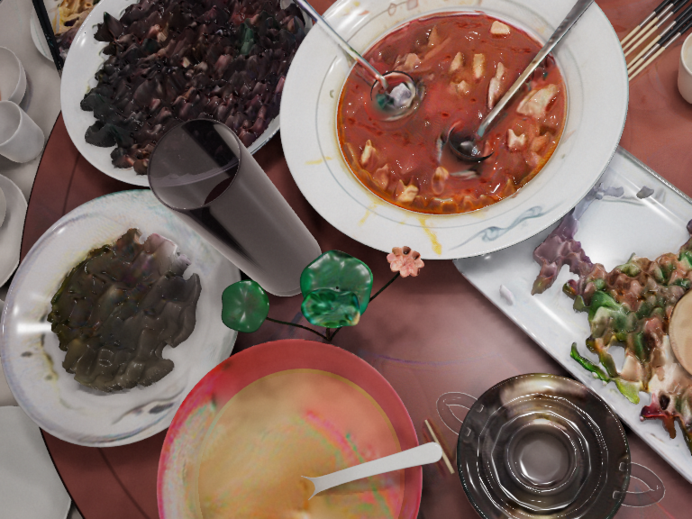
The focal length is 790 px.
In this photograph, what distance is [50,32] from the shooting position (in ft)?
3.90

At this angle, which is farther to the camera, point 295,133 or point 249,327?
point 295,133

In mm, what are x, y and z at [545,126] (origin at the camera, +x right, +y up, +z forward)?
(220, 147, 873)

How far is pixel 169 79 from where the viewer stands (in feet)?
3.37

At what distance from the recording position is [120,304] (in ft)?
3.13

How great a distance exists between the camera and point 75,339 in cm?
93.9

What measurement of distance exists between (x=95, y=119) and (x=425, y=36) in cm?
45.1

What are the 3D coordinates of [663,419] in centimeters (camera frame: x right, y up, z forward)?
(30.4, -15.3, 75.6)

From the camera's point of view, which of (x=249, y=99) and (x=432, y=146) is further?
(x=249, y=99)

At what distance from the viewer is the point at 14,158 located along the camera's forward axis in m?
1.13

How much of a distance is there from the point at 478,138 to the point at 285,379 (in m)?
0.34

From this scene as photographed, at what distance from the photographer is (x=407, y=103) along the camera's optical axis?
921 mm

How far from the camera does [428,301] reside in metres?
0.90

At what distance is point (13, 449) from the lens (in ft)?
3.29

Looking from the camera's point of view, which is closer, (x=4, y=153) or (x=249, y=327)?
(x=249, y=327)

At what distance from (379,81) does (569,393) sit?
41.3 centimetres

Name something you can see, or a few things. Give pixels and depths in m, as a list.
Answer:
- round dark metallic dish [570,457]: 0.777 m
- steel soup ladle [557,37]: 0.876 m

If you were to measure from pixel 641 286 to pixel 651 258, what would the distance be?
44 mm
